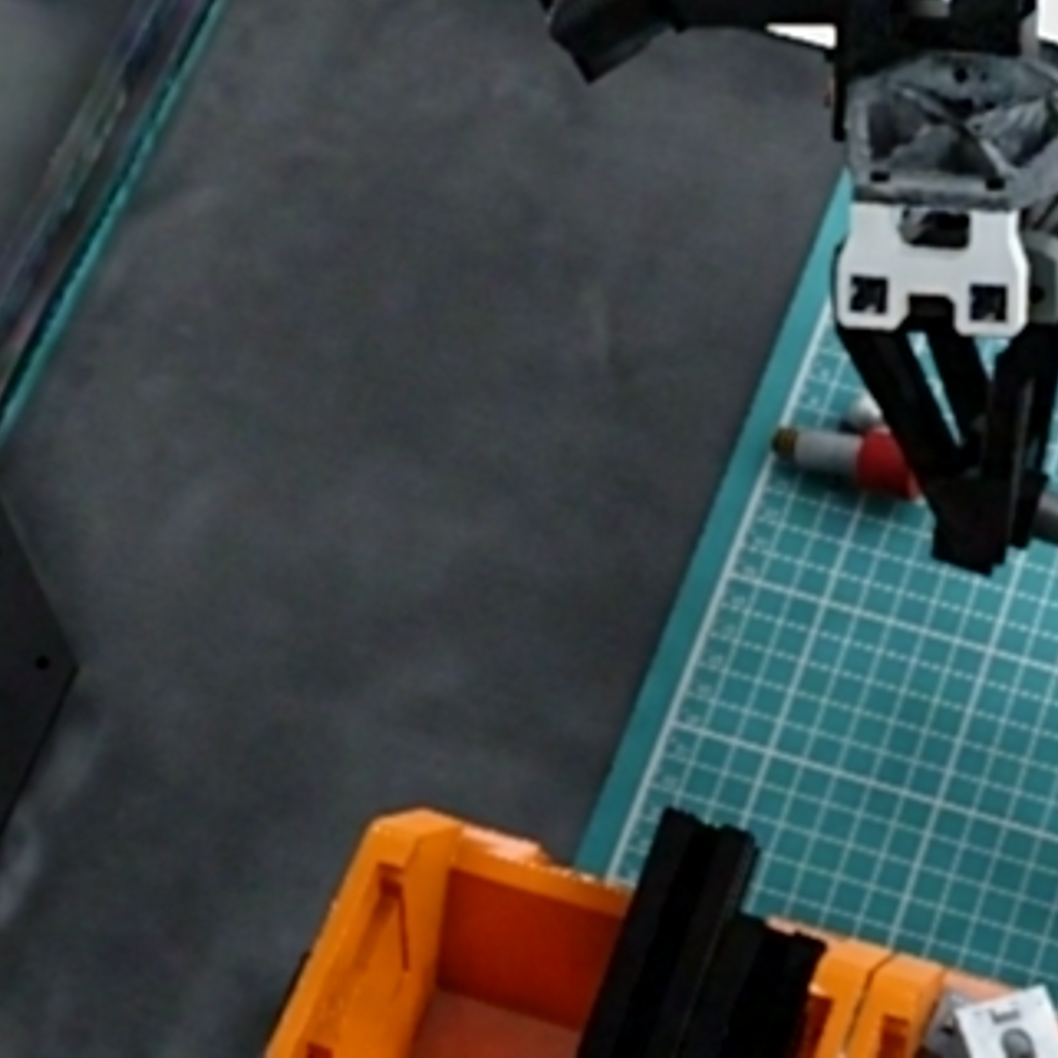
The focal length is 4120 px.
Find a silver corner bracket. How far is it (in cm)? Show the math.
Pixel: (1043, 1033)
Edge pixels: (959, 1047), (1057, 1020)
Size in pixels = √((1057 - 959)² + (1047 - 1020)²) = 102 px
Physical size ≈ 2.1 cm
Depth = focal length × physical size / size in pixels = 4120 × 2.1 / 102 = 84.8 cm
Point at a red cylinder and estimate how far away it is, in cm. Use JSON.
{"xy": [881, 466], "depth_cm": 119.4}
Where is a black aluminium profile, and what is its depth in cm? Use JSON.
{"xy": [700, 898], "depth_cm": 84.4}
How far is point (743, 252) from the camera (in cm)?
125.6
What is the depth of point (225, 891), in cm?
114.4
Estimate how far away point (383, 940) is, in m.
0.836
